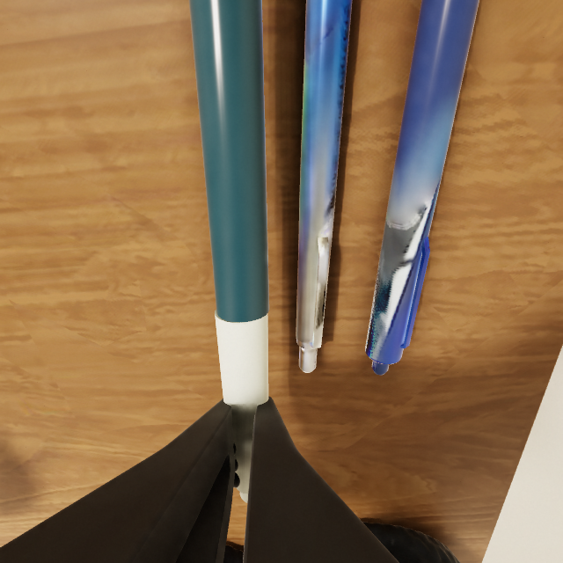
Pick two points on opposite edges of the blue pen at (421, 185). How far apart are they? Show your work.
Actual size ≈ 1.2 cm
Endpoints: (391, 180), (438, 189)
Size in the image = √((438 − 391)² + (189 − 180)²) = 48 px
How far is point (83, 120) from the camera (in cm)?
8.5
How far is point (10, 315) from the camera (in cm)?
11.4
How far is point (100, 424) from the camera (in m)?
0.139
